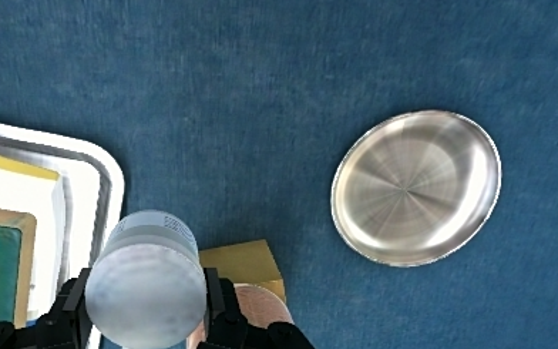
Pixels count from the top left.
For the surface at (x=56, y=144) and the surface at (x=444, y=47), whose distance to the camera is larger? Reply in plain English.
The surface at (x=444, y=47).

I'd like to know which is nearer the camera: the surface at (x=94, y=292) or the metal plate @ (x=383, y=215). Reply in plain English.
That would be the surface at (x=94, y=292).

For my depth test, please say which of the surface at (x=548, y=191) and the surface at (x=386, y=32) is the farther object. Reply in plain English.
the surface at (x=548, y=191)

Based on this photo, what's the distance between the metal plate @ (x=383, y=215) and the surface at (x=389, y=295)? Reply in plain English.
About 85 mm, straight-line.

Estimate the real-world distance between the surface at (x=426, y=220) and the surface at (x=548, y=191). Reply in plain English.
Looks like 104 mm.

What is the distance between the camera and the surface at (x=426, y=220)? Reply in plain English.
389 mm, roughly.

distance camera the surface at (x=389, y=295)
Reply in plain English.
Around 409 mm.

